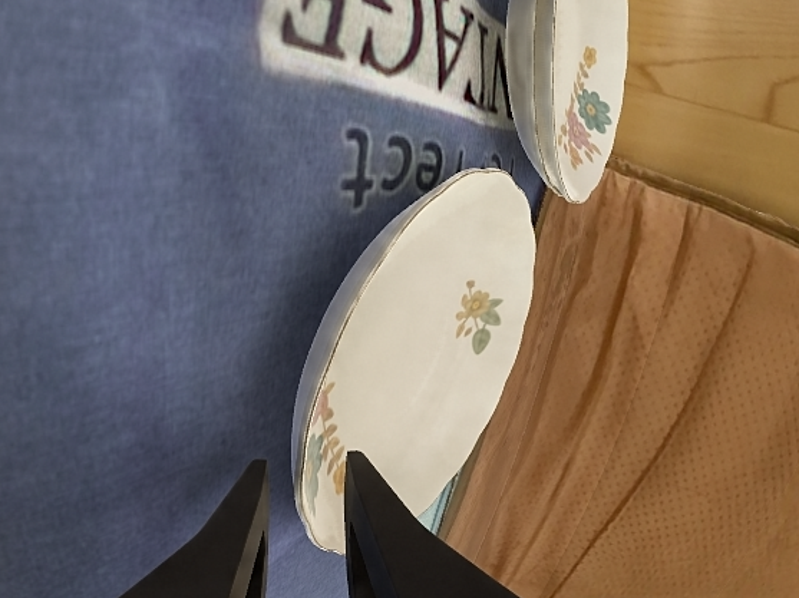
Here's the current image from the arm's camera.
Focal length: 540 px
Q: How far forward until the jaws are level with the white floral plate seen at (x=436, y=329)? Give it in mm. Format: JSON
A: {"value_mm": 62}
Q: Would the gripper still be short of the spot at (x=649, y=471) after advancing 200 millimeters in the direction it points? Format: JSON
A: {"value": false}
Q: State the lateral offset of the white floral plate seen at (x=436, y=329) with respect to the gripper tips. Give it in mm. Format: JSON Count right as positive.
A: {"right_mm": 41}
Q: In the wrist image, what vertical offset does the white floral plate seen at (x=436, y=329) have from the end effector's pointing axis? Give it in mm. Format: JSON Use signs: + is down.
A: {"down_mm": -1}
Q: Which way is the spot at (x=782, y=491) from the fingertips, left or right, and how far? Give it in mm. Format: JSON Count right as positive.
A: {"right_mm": 267}
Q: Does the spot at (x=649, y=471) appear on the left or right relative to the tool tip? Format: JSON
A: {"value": "right"}
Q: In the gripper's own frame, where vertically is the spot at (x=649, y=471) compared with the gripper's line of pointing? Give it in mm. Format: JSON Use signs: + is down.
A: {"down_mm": 137}
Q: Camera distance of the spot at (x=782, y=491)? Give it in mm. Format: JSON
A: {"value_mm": 210}
